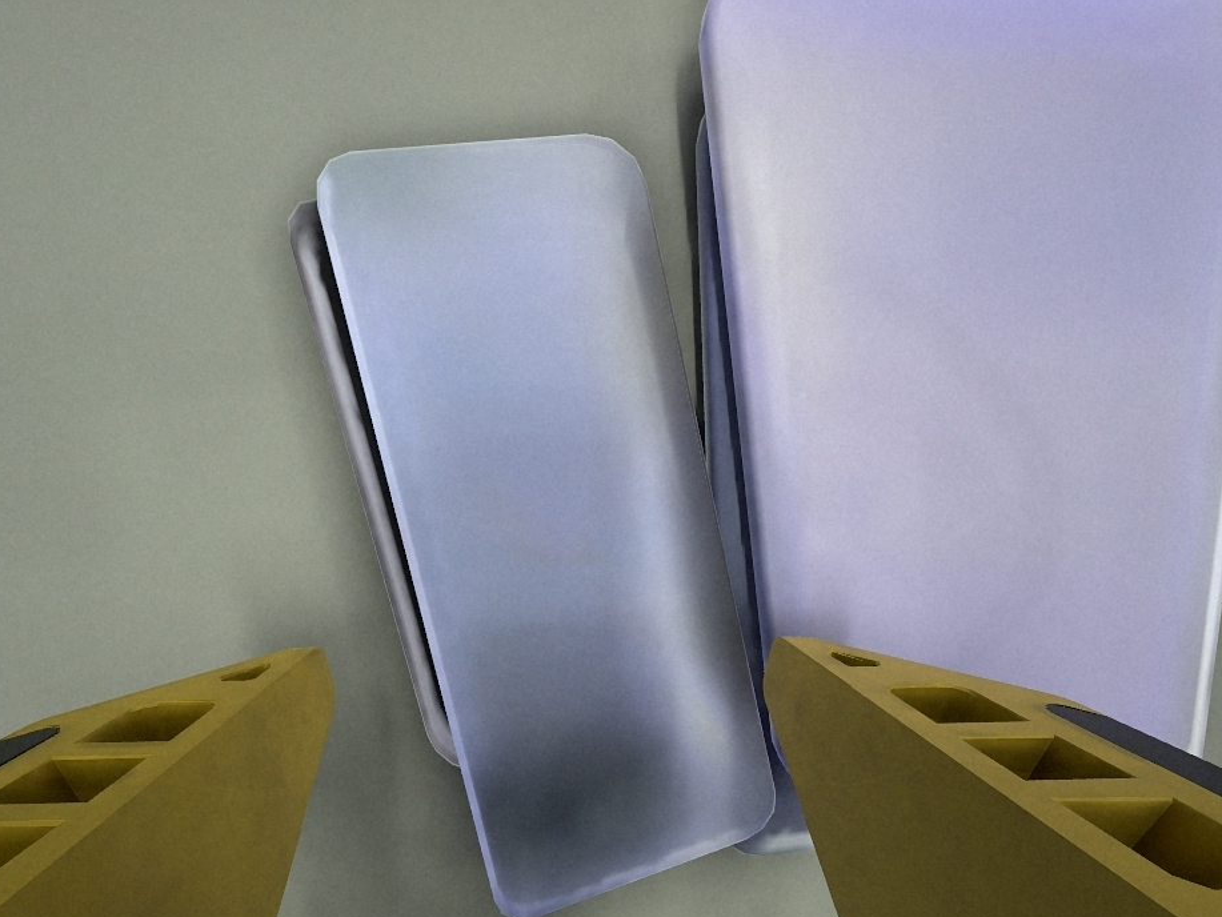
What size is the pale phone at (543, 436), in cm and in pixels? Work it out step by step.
Actual size ≈ 16.0 cm
Opposite edges: (468, 142), (654, 872)
Apparent size = sqrt((654 - 468)^2 + (872 - 142)^2) = 753 px
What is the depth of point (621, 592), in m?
0.111
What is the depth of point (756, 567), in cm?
11.4
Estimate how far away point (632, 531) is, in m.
0.108
